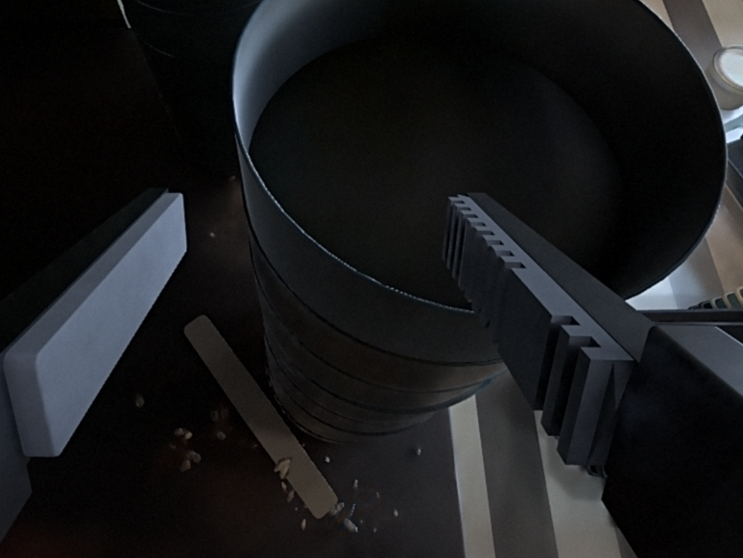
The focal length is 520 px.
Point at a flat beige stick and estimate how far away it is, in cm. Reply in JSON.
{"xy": [250, 401], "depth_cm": 50.7}
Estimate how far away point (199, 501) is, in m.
0.474
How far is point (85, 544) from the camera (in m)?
0.460
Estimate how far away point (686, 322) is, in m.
1.096
